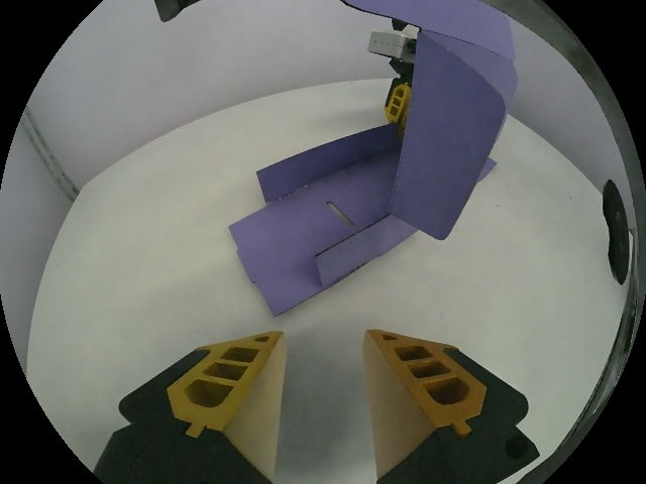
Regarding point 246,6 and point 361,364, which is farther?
point 246,6

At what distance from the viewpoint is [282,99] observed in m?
0.404

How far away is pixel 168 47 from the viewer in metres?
0.259

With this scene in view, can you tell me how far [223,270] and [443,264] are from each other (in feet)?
0.565

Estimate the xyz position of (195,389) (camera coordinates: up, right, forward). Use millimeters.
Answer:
(-38, -33, 42)

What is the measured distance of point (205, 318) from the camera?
143 millimetres

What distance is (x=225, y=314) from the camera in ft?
0.476

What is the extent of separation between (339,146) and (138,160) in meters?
0.422

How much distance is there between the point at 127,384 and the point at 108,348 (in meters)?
0.046

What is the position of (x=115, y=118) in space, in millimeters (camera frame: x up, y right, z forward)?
(284, -476, 302)

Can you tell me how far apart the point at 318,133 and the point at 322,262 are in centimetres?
22.6

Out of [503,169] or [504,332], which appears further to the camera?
[503,169]

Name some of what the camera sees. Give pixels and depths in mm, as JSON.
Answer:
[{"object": "purple box", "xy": [304, 251], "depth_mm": 168}]

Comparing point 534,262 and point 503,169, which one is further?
point 503,169

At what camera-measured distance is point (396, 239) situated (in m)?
0.158

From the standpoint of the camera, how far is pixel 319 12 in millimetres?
321

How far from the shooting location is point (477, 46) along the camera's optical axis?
0.065 meters

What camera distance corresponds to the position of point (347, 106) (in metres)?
0.348
